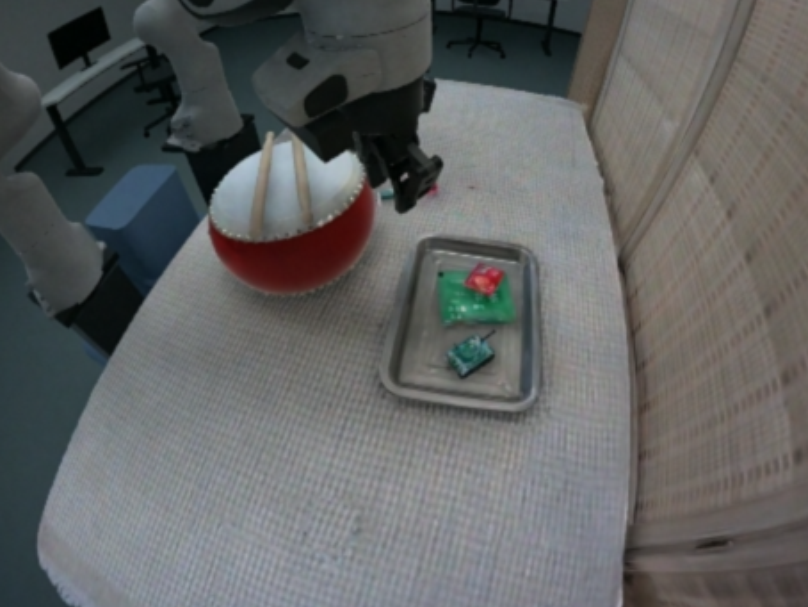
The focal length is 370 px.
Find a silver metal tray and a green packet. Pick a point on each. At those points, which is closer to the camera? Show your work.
Silver metal tray: at (408, 360), depth ≈ 43.7 cm
Green packet: at (460, 299), depth ≈ 48.3 cm
Comparison: 43.7 < 48.3
Answer: silver metal tray
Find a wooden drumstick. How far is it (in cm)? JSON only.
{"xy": [267, 153], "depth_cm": 45.7}
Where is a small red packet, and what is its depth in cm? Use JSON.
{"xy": [481, 275], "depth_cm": 49.7}
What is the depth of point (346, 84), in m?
0.206
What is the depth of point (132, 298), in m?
0.582
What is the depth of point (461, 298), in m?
0.484
